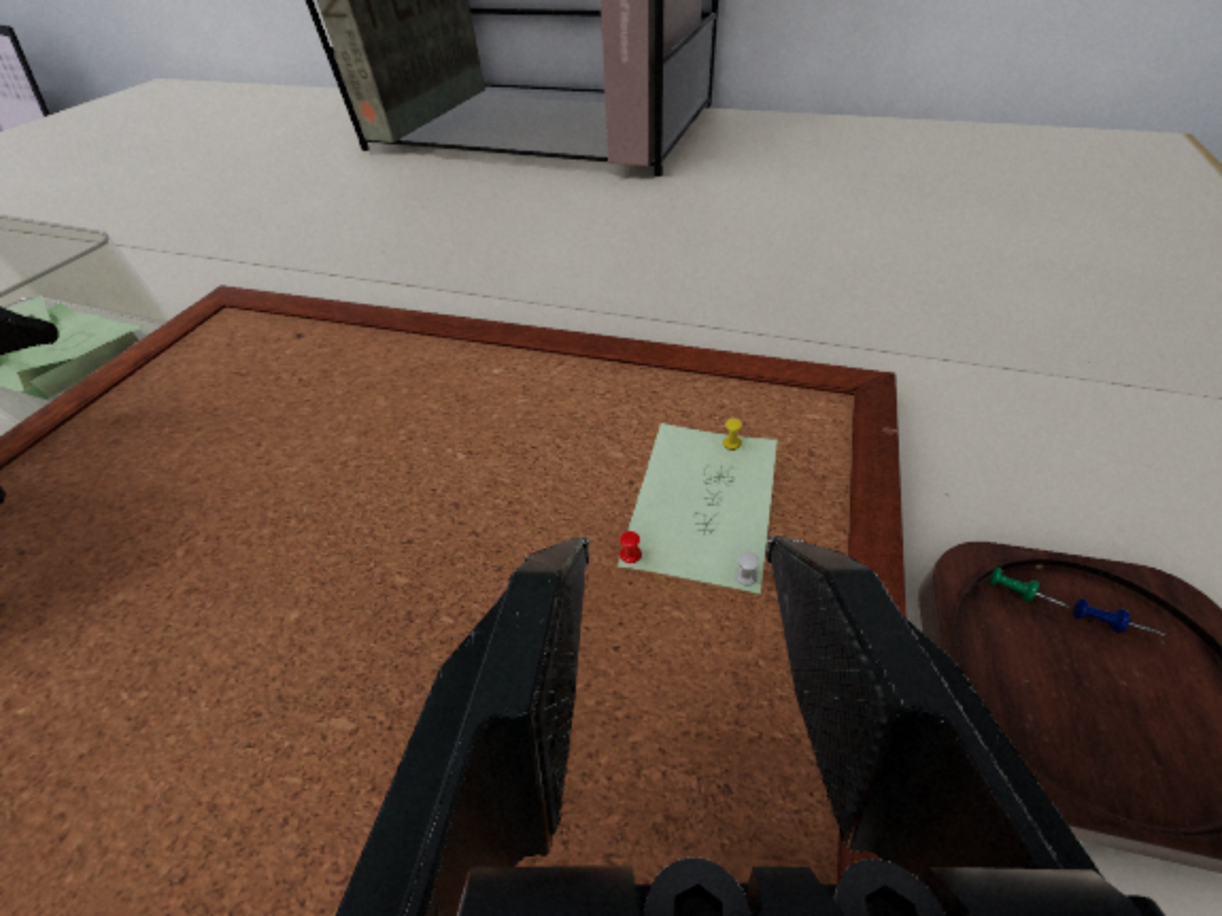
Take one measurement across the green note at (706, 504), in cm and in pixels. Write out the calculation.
Physical span ≈ 5.1 cm
Edges: (639, 492), (769, 517)
Span in the image = √((769 − 639)² + (517 − 492)²) = 132 px
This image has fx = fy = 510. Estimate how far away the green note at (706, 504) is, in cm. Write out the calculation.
Distance = focal length × physical span ÷ span in the image = 510 × 5.1 ÷ 132 = 19.7 cm
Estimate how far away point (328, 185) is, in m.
0.453
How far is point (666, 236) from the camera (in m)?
0.372
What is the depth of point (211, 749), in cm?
15.2
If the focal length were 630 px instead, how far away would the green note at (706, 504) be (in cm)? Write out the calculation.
Distance = focal length × physical span ÷ span in the image = 630 × 5.1 ÷ 132 = 24.3 cm
